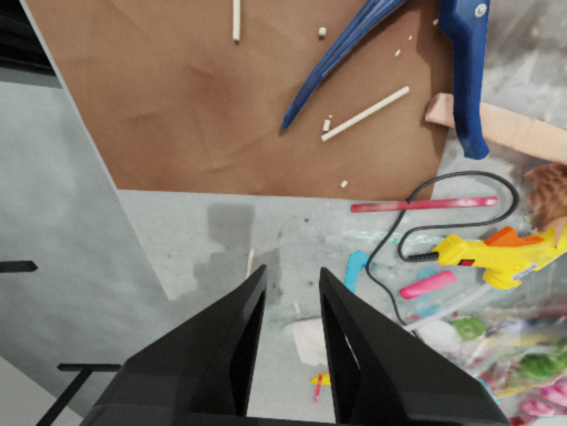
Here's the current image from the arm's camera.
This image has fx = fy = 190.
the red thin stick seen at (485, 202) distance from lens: 18.5 cm.
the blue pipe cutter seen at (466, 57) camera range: 12.5 cm.
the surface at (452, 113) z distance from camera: 14.9 cm.
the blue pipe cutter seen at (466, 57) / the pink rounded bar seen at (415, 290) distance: 23.1 cm.
